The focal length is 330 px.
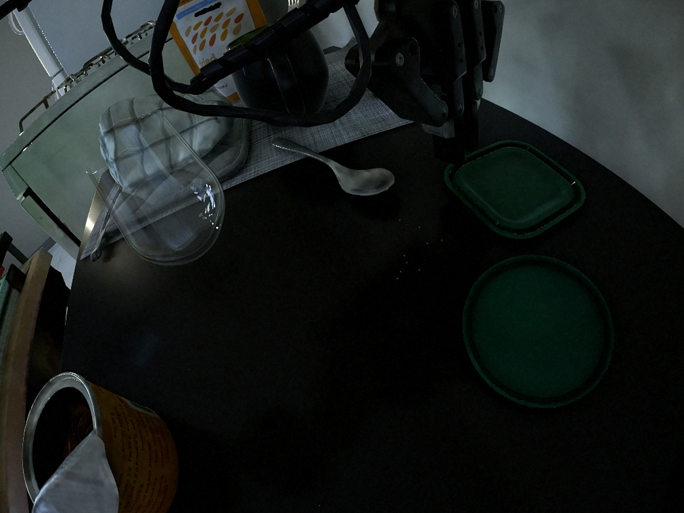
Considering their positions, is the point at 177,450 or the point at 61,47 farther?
the point at 61,47

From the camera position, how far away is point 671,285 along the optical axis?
12.9cm

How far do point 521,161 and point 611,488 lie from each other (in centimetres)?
22.5

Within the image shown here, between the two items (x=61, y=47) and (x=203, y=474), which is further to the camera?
(x=61, y=47)

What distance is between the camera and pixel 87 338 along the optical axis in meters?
0.230

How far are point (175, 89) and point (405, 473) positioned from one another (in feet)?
0.714

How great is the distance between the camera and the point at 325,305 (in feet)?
0.631

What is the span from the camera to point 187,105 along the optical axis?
106mm

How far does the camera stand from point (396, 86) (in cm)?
12.9

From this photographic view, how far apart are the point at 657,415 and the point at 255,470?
21.0 cm

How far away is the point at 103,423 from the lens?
0.111m

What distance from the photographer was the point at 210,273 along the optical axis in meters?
0.235

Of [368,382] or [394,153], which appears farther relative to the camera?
[394,153]

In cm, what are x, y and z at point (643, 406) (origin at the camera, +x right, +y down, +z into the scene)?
(15.1, 7.5, 10.2)

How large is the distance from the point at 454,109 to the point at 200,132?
0.279 meters

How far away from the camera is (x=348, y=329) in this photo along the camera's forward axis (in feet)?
0.587

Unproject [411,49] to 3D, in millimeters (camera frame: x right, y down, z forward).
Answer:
(31, -91, 122)

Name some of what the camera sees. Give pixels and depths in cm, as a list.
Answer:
- silver spoon (352, 186): 24.9 cm
- green rectangular lid (502, 185): 21.0 cm
- clear stemless glass (143, 160): 16.9 cm
